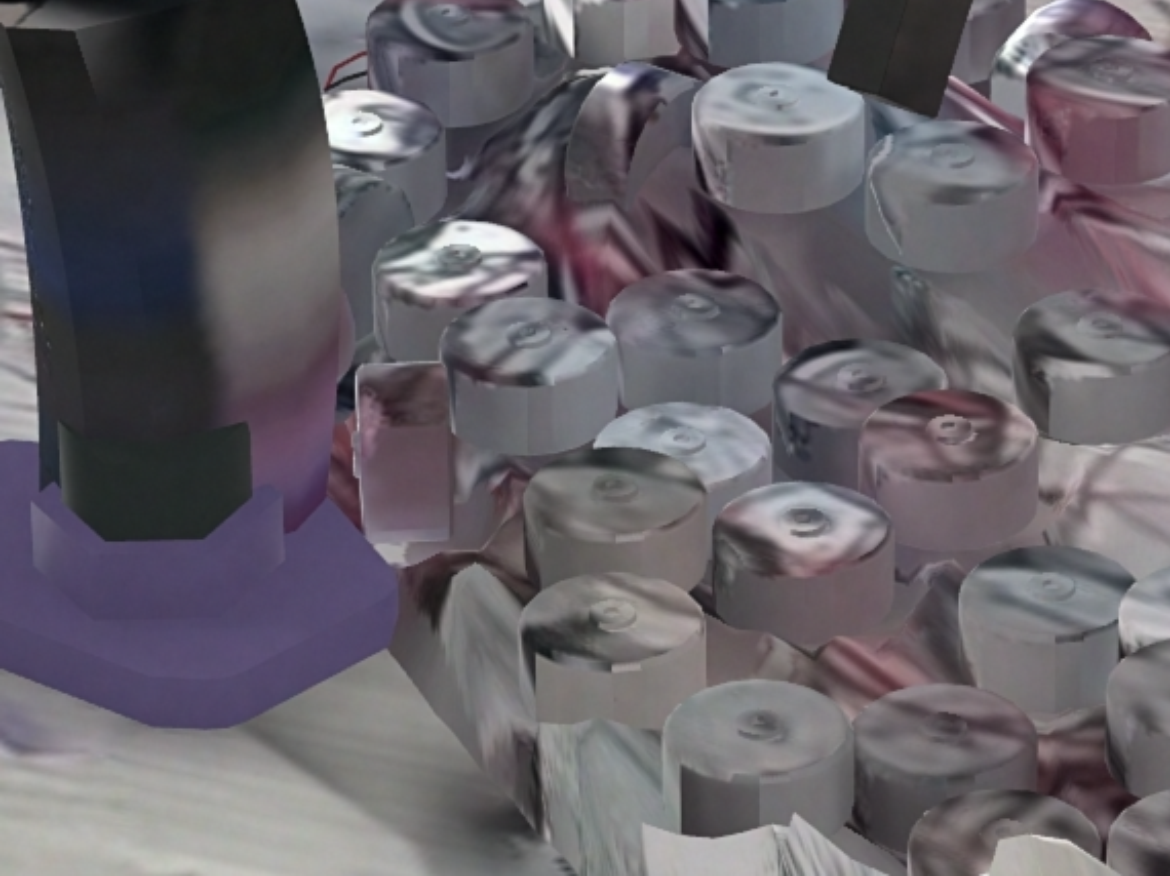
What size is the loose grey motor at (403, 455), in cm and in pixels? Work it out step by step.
Real size ≈ 2.4 cm
Edge pixels: (403, 363), (403, 541)
Size in the image = 541 - 363 = 178 px
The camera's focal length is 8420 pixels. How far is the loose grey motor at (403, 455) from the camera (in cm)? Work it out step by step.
Depth = focal length × real size / size in the image = 8420 × 2.4 / 178 = 113.5 cm
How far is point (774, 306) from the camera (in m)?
1.157
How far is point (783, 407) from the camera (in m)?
1.145
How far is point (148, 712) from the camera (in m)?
1.091
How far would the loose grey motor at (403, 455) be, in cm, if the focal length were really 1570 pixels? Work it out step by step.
Depth = focal length × real size / size in the image = 1570 × 2.4 / 178 = 21.2 cm
